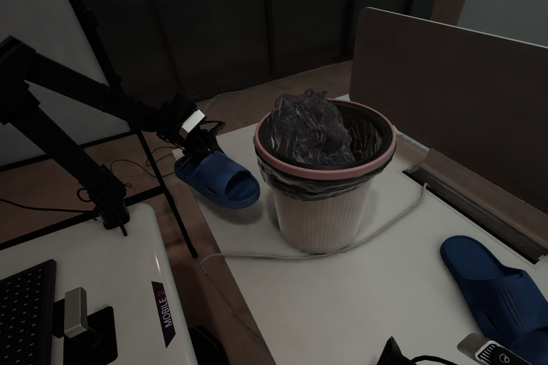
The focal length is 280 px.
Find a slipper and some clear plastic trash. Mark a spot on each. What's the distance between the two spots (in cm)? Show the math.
Slipper: pixel (223, 180), depth ≈ 60.6 cm
Clear plastic trash: pixel (327, 139), depth ≈ 41.8 cm
Offset in the image plane ≈ 20.4 cm
Depth offset = 60.6 − 41.8 = 18.8 cm
Distance = √(offset in the image plane² + depth offset²) = √(20.4² + 18.8²) = 27.7 cm
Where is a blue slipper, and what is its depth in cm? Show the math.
Pixel: (523, 320)
Opposite edges: (478, 326), (537, 286)
Size in the image = √((537 − 478)² + (326 − 286)²) = 71 px
Real size ≈ 11.5 cm
Depth = focal length × real size / size in the image = 280 × 11.5 / 71 = 45.4 cm
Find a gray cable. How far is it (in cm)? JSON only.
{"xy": [236, 254], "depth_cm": 61.4}
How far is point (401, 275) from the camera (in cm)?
57.3
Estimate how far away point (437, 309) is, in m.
0.52
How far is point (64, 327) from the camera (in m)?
0.41
